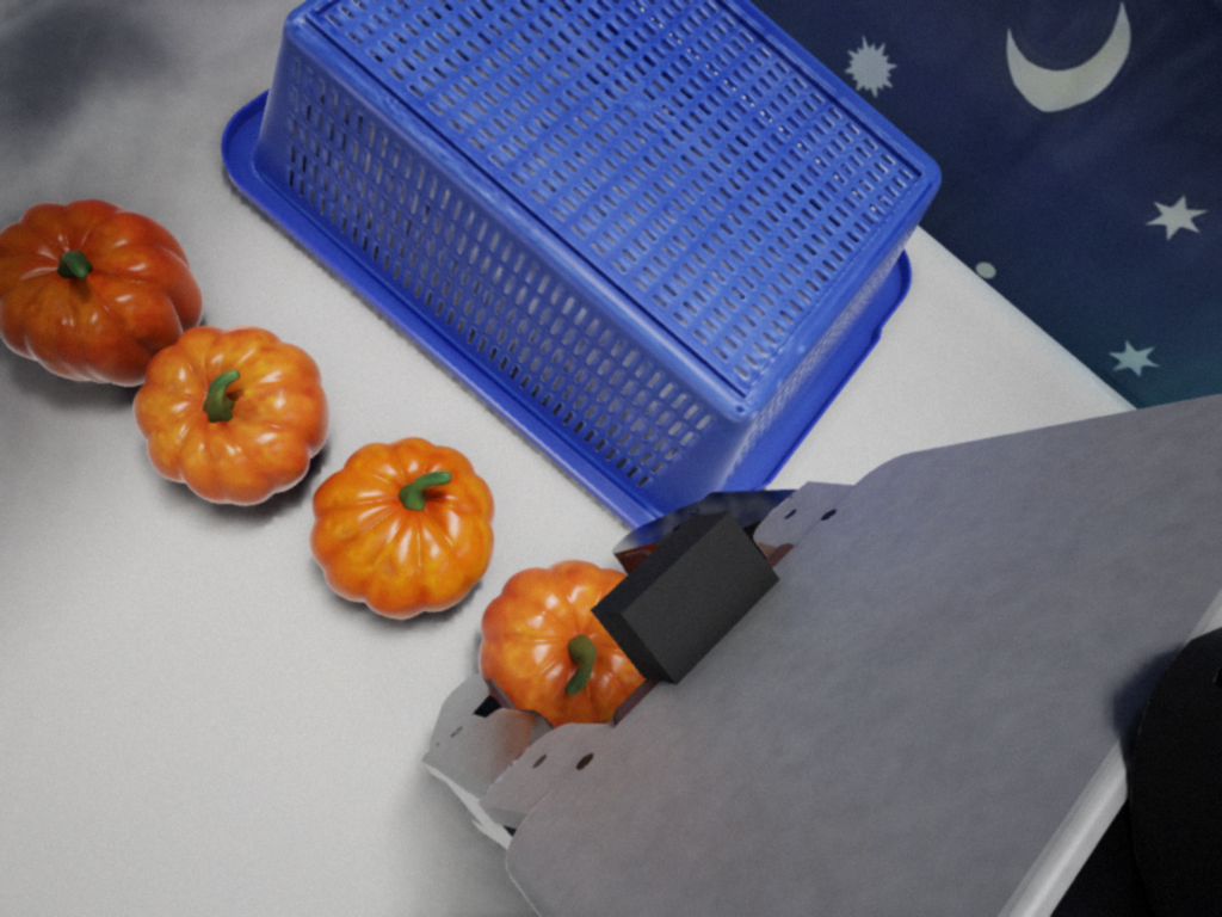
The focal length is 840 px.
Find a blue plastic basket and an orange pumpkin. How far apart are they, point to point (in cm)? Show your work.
Blue plastic basket: pixel (761, 429), depth ≈ 42.9 cm
Orange pumpkin: pixel (372, 531), depth ≈ 36.4 cm
Gap in the image plane ≈ 18.7 cm
Depth gap = 42.9 − 36.4 = 6.5 cm
Straight-line distance = √(gap in the image plane² + depth gap²) = √(18.7² + 6.5²) = 19.8 cm
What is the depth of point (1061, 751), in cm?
11.1
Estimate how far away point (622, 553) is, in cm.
37.5
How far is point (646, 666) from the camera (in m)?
0.22
